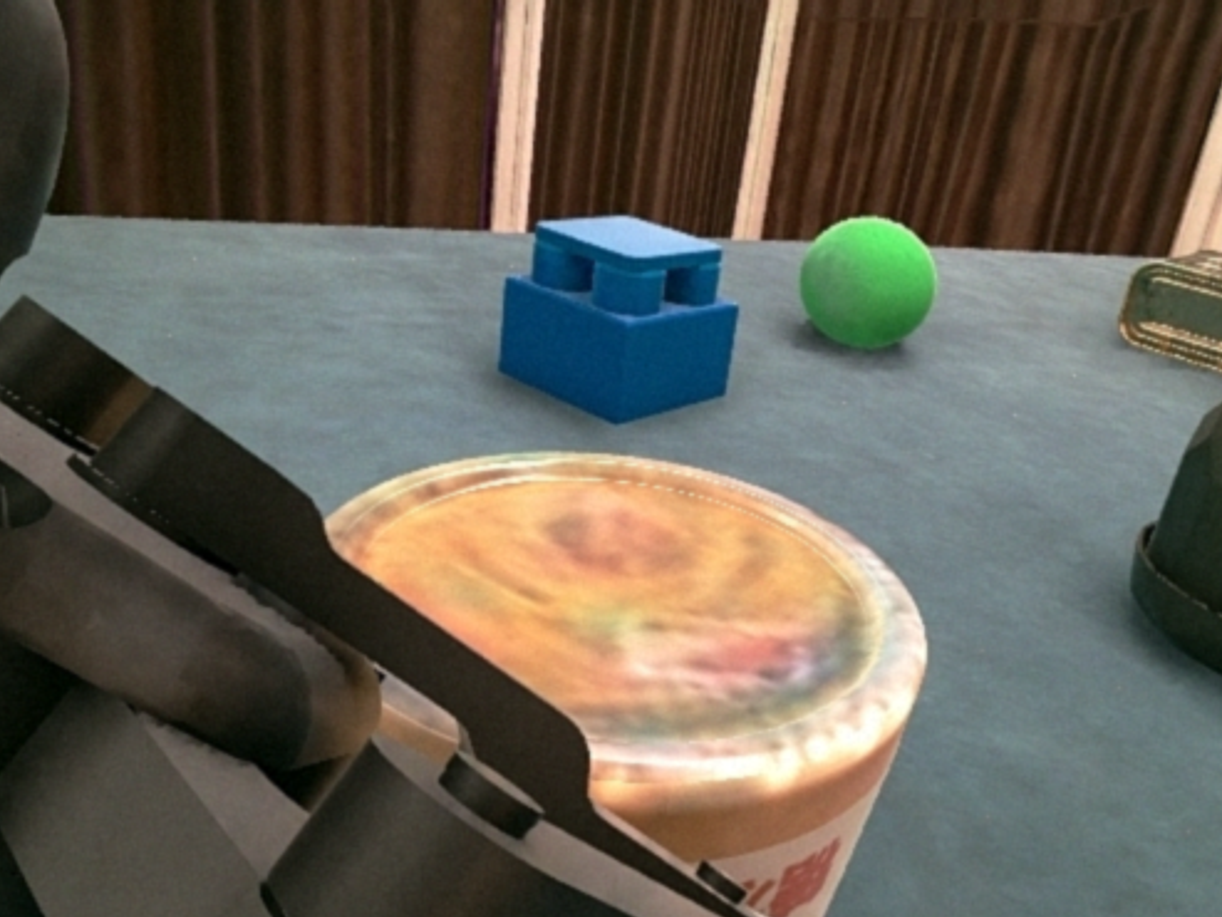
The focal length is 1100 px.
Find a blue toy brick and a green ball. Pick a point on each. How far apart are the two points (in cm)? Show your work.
Blue toy brick: at (578, 328), depth ≈ 39.3 cm
Green ball: at (878, 291), depth ≈ 50.2 cm
Gap in the image plane ≈ 12.7 cm
Depth gap = 50.2 - 39.3 = 10.9 cm
Distance = sqrt(gap in the image plane^2 + depth gap^2) = sqrt(12.7^2 + 10.9^2) = 16.7 cm
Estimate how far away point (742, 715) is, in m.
0.13
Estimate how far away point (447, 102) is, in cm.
85.5
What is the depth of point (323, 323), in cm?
44.8
